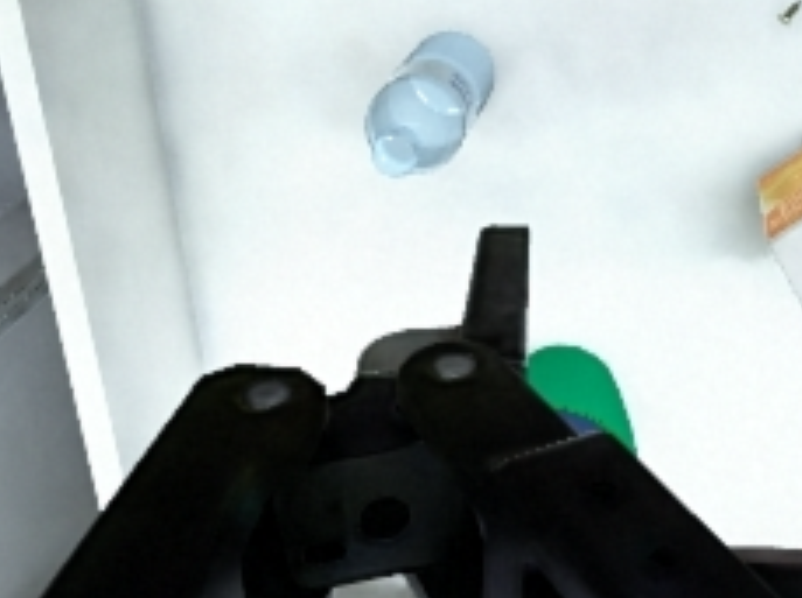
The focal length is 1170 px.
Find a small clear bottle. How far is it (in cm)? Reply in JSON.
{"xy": [432, 75], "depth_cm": 43.6}
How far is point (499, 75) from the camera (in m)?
0.507
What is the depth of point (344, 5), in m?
0.504
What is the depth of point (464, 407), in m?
0.114
